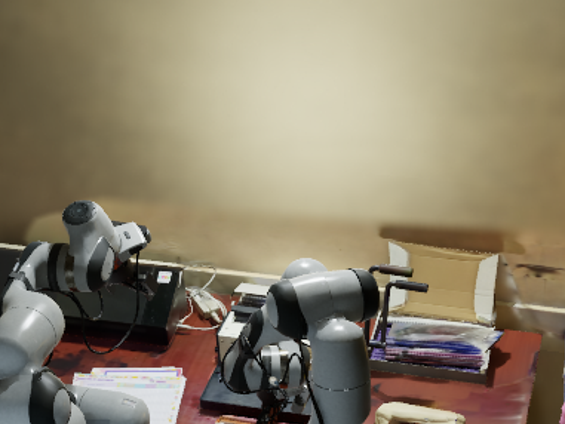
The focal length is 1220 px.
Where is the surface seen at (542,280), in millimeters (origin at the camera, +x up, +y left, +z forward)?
(-181, -685, 3193)

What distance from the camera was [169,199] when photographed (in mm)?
3391

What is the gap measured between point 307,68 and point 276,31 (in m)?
0.118

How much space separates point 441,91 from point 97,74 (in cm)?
90.3

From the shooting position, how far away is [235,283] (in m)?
3.460

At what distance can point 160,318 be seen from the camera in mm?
3212

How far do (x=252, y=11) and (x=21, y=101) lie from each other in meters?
0.730

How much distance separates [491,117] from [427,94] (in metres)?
0.167

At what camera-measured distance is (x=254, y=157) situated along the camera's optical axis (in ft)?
10.650

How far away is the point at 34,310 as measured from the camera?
2.264 meters

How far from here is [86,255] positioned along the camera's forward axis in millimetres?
2477

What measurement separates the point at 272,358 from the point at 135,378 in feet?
2.068

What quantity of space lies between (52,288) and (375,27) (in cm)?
101.6

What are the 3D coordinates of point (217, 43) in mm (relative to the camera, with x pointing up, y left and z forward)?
(418, 160, 3104)

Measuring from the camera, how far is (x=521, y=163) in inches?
119.49

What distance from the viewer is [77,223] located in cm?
248.2

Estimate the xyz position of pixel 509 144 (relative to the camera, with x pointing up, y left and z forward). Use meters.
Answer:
(0.168, -0.562, 3.017)

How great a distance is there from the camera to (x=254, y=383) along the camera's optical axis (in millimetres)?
2618
